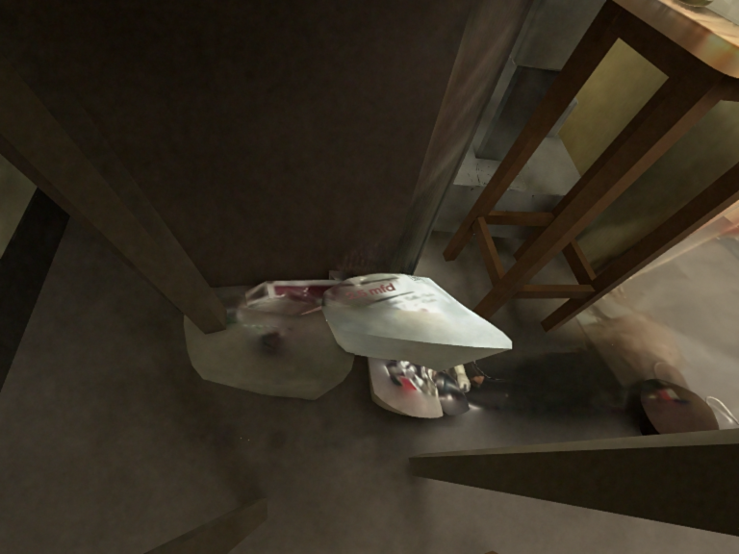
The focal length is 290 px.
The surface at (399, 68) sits 25 centimetres from the camera.
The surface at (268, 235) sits 41 centimetres from the camera.
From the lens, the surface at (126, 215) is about 25 centimetres away.
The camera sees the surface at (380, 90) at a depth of 26 centimetres.
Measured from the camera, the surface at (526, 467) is 25 centimetres away.
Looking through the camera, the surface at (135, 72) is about 23 centimetres away.
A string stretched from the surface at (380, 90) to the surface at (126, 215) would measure 25 centimetres.
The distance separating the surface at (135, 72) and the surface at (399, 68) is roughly 21 centimetres.
